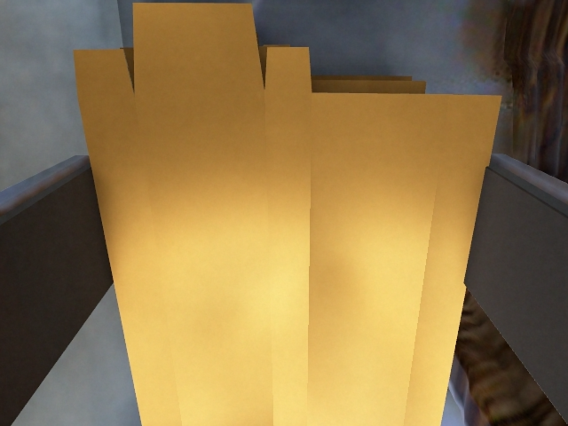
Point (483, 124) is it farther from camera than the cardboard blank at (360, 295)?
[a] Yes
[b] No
b
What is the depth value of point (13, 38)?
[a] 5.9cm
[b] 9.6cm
b
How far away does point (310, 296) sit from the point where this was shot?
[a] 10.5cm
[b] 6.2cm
a
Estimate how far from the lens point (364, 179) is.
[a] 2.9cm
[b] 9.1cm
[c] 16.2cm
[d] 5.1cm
b
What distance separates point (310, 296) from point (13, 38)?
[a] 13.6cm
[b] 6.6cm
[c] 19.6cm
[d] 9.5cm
d
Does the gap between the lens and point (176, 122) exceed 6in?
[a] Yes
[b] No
b
